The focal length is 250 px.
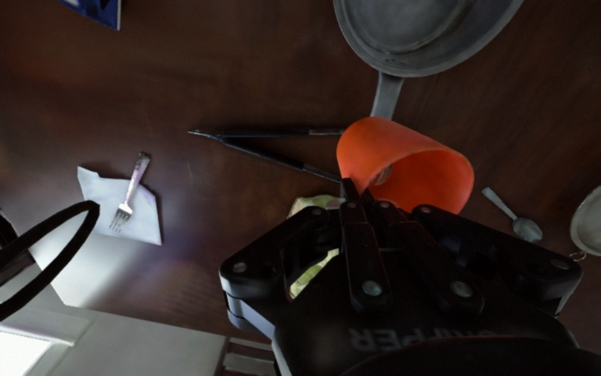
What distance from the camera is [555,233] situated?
409mm

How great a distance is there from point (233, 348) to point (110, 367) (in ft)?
1.70

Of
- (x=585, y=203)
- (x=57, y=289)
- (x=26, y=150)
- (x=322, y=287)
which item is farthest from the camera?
(x=57, y=289)

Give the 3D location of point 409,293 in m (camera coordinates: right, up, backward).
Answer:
(0.035, -0.033, -0.079)

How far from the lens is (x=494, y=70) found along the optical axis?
0.963 ft

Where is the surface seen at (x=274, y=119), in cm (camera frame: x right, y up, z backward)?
(-3.8, 9.8, -35.6)

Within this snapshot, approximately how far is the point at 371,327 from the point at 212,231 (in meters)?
0.47

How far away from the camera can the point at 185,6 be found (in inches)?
11.51

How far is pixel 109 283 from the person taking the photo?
0.64m

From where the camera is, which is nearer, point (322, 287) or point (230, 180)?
point (322, 287)

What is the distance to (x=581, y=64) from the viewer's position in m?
0.28

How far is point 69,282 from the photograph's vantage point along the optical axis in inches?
26.15

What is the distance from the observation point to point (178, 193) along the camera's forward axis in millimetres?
451

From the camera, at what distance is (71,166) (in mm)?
444

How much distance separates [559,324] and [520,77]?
339 mm

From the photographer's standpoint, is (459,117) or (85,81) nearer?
(459,117)

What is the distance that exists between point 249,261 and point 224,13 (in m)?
0.31
